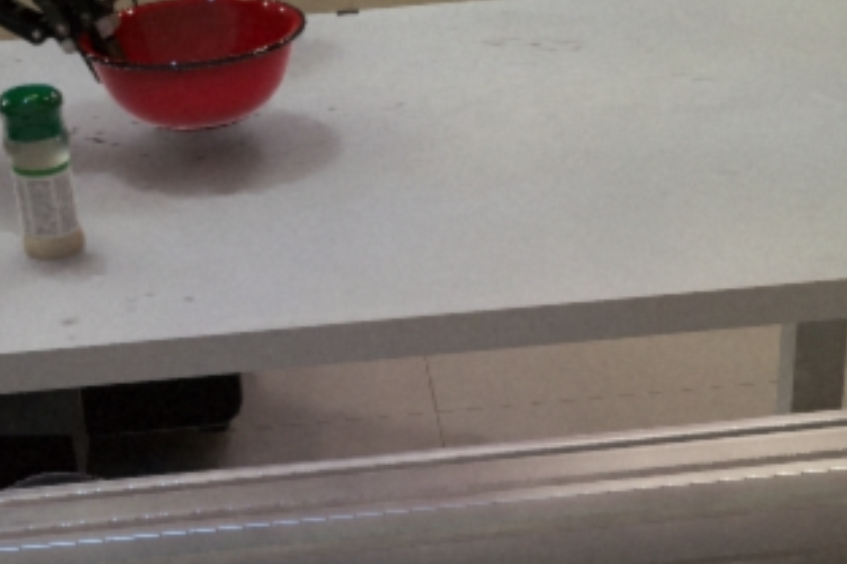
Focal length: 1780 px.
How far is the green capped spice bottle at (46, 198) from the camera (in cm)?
109.3
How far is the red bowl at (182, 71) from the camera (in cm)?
118.4
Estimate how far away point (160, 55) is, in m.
1.273
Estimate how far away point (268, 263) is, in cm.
106.7
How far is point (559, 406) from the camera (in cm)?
201.0
